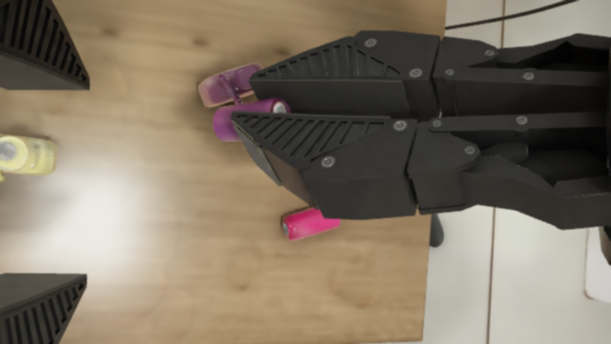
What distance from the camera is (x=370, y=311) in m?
0.428

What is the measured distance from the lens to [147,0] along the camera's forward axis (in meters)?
0.368

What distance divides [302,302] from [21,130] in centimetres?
20.9

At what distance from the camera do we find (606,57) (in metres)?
0.205

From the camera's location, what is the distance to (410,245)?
1.443ft

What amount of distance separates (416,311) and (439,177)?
0.897ft

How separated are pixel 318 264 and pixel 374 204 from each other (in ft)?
0.701

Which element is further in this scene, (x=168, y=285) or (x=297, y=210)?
(x=297, y=210)

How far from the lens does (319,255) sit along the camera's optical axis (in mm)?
413

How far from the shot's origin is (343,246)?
42.0 cm

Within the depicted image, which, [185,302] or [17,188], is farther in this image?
[185,302]

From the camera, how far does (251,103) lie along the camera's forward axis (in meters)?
0.245

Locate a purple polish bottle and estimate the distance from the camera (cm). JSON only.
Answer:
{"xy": [223, 87], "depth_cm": 33.6}

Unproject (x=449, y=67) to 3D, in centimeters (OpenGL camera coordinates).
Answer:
(5.2, 3.8, -21.4)

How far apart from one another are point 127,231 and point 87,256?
0.089 ft

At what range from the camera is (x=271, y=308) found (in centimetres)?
40.1

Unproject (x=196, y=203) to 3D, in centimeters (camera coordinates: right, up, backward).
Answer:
(-7.0, -2.0, -38.1)

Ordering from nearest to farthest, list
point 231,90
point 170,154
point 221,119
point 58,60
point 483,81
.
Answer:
point 58,60, point 483,81, point 221,119, point 231,90, point 170,154
